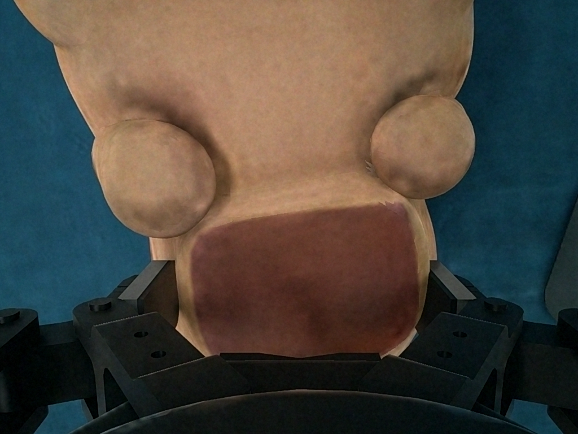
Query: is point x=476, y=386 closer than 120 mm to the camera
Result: Yes.
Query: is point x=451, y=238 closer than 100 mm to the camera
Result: No.
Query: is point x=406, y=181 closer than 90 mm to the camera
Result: No.
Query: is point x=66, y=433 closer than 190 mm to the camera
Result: No.
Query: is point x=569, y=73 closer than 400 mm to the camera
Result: Yes.
